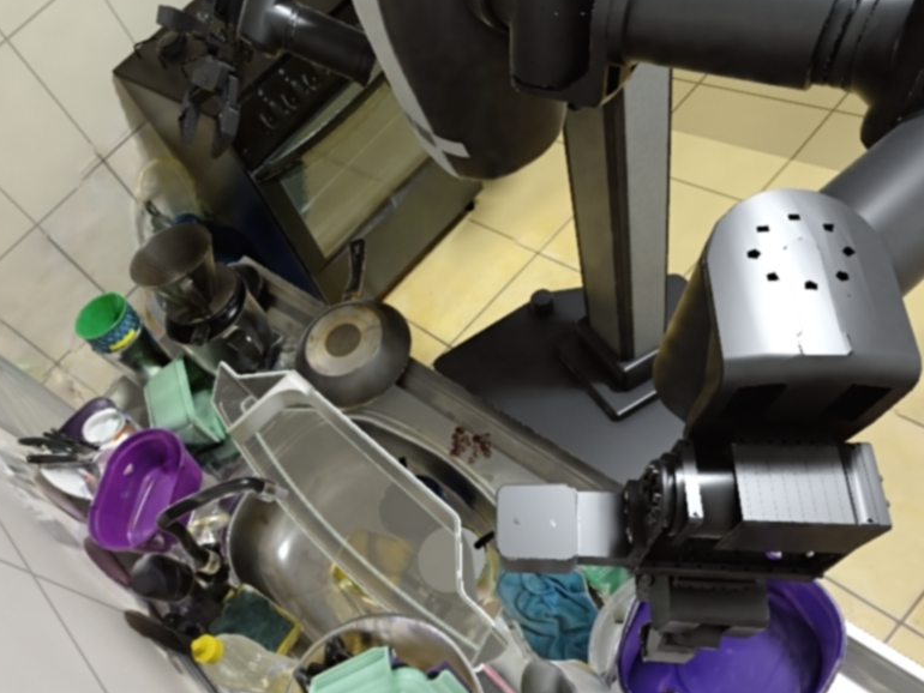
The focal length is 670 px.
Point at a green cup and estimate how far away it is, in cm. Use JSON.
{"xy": [114, 315], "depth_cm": 114.7}
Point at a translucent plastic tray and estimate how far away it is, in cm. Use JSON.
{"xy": [389, 550], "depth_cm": 92.0}
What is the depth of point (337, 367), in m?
1.053
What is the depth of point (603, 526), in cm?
37.9
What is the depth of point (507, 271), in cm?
214.7
